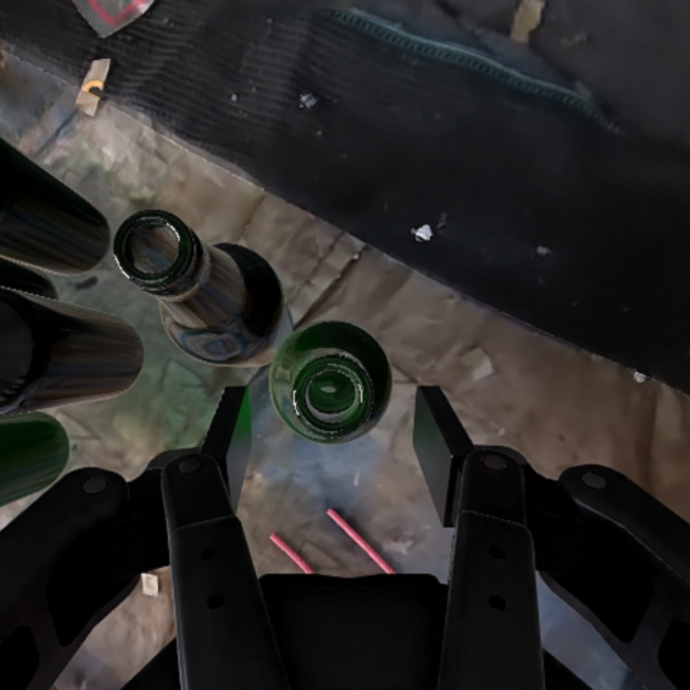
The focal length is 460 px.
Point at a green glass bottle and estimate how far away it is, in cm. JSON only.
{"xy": [319, 388], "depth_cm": 39.3}
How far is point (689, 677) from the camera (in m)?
0.08
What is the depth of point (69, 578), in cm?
9.8
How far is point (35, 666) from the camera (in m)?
0.08
